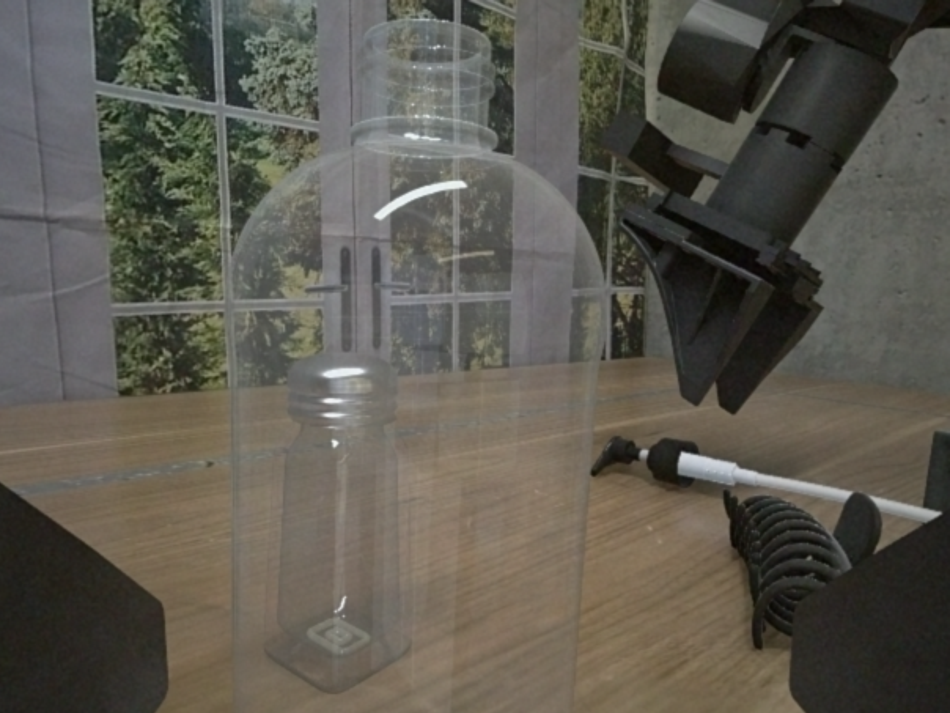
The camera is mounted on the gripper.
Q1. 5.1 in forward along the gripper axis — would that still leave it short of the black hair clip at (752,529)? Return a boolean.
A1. True

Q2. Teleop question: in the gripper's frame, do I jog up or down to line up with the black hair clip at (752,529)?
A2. Shift down.

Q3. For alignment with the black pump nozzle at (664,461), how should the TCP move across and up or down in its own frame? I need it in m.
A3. Move 0.13 m right and 0.07 m down.

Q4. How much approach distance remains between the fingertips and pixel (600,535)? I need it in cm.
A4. Something like 25 cm.

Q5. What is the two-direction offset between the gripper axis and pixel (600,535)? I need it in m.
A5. You'd move 0.07 m right and 0.08 m down.

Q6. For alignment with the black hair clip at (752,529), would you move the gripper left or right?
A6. I'm going with right.

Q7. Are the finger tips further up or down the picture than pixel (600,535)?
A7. In the picture, the finger tips appear further down.

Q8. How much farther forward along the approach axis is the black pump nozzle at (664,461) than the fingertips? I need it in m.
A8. That'd be 0.33 m.

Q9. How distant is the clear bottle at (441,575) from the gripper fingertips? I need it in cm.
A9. The gap is 2 cm.

